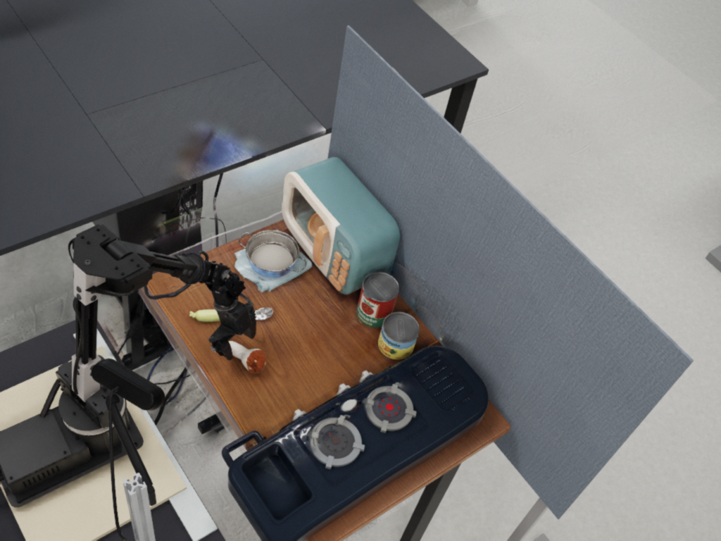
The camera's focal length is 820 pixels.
<question>Estimate the real-world distance between the red tomato sauce can @ x=369, y=313 and the dark blue toy stove @ x=296, y=481. (in metres) Digits only.</question>
<answer>0.34</answer>
<question>Let me know the depth of the teal toy microwave. (in metres) Digits only.</question>
<answer>1.49</answer>
<question>Tell me which of the dark blue toy stove and the light blue cloth is more distant from the lens.</question>
<answer>light blue cloth</answer>
<question>To grasp the silver pot, what opening width is needed? (in metres) Digits only.</question>
<answer>0.10</answer>
